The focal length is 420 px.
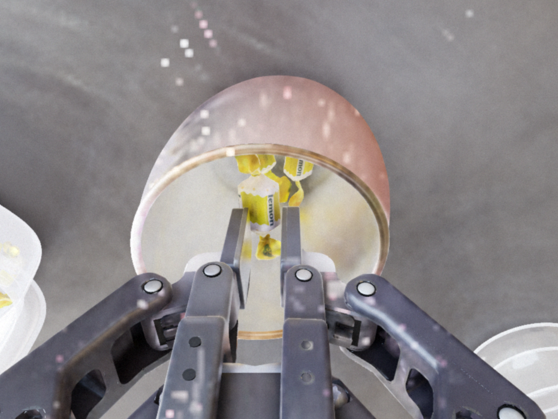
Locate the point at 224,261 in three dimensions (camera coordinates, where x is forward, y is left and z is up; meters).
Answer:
(0.139, 0.018, -0.017)

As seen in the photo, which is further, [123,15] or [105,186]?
[105,186]

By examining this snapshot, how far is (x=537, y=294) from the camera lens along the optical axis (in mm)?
293

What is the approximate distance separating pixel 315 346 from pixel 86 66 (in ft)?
0.59

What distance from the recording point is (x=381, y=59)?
0.667 ft

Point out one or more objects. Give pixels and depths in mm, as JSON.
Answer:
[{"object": "sweet", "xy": [265, 199], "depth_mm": 163}]

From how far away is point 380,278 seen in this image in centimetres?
12.8

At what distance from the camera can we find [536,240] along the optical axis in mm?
267

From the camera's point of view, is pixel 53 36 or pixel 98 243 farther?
pixel 98 243

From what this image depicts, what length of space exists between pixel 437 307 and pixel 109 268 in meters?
0.23

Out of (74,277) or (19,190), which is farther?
(74,277)

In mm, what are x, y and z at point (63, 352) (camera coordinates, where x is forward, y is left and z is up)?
(106, 54, -36)

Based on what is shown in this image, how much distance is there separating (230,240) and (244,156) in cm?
3.2

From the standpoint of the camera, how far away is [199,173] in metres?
0.22

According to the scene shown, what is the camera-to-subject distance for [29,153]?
23.2 centimetres

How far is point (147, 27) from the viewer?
19.5 cm

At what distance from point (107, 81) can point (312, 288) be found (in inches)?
6.14

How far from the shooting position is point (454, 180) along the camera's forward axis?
0.24m
